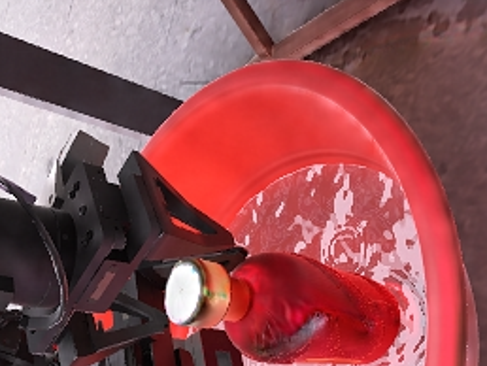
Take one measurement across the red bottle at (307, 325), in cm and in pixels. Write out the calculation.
Real span ~ 7.6 cm
Endpoints: (297, 363), (324, 264)
Apparent span = sqrt((324 - 297)**2 + (363 - 264)**2) = 103 px
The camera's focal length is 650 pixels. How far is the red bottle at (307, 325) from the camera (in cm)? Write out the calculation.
Depth = focal length * real span / apparent span = 650 * 7.6 / 103 = 48.0 cm
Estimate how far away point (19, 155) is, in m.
1.380
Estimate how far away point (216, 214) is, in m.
0.702
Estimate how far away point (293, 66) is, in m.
0.498
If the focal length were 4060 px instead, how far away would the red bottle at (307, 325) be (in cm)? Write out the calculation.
Depth = focal length * real span / apparent span = 4060 * 7.6 / 103 = 299.6 cm
